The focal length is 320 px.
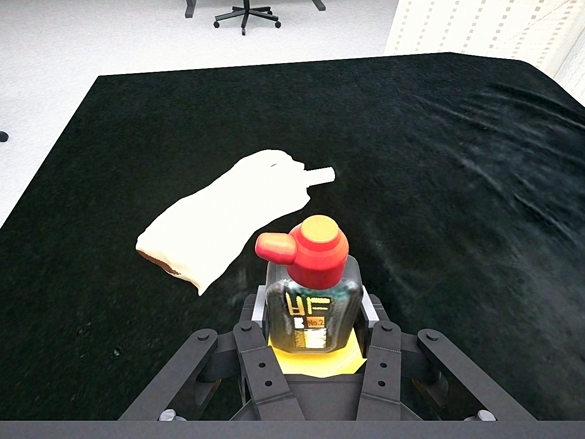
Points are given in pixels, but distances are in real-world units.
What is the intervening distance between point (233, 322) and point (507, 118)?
490 millimetres

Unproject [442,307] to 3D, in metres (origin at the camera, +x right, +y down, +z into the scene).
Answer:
(0.127, 0.075, 0.271)

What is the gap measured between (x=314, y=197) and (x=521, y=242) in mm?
214

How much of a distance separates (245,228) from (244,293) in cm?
6.2

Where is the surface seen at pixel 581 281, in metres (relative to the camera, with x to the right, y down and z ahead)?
(0.260, 0.055, 0.287)

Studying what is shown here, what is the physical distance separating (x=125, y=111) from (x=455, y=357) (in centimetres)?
54.8

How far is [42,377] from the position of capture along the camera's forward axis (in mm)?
236

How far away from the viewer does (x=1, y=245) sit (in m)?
0.322

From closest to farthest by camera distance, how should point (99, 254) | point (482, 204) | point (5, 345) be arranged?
point (5, 345), point (99, 254), point (482, 204)

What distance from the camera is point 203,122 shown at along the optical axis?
47.9 centimetres

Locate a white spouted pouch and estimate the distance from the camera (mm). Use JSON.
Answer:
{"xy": [229, 211], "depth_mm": 317}

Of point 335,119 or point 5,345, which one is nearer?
point 5,345

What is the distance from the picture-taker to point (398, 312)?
26.9cm

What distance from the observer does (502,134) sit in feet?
1.470

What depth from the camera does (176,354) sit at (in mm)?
128

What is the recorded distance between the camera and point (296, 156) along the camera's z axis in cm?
41.8

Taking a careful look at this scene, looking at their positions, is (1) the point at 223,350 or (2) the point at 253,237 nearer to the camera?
(1) the point at 223,350

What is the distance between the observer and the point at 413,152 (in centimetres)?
42.2
